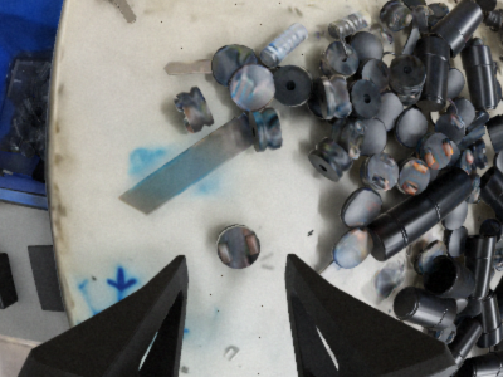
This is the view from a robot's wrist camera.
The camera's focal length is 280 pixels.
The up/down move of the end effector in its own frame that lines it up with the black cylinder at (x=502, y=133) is 2.0 inches up.
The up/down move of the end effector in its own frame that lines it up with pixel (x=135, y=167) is 1.1 inches up.
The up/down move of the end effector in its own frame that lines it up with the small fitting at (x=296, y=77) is 2.8 inches up.
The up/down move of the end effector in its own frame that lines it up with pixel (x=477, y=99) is 2.7 inches up.
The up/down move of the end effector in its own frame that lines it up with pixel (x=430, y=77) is 3.1 inches up.
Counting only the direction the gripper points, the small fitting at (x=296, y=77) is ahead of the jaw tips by 1.7 inches.
